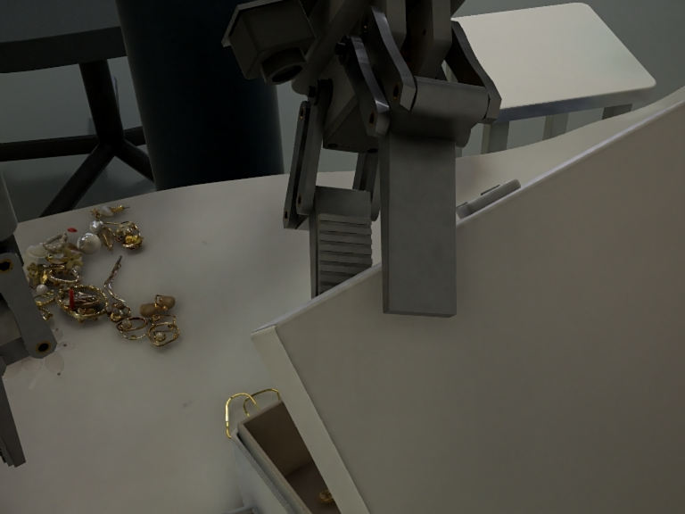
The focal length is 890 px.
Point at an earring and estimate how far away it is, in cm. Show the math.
Location: (51, 275)
Edges: (49, 279), (80, 276)
Size in the image = sqrt((80 - 49)^2 + (279 - 276)^2) = 31 px
Real size ≈ 2.0 cm
Distance from the camera = focal length * real size / size in the image = 890 * 2.0 / 31 = 57.4 cm
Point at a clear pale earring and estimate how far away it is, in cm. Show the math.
Location: (58, 363)
Edges: (50, 370), (66, 340)
Size in the image = sqrt((66 - 50)^2 + (370 - 340)^2) = 34 px
Real size ≈ 2.0 cm
Distance from the camera = focal length * real size / size in the image = 890 * 2.0 / 34 = 52.4 cm
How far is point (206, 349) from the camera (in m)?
0.558
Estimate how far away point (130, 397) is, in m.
0.531
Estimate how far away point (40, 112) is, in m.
2.112
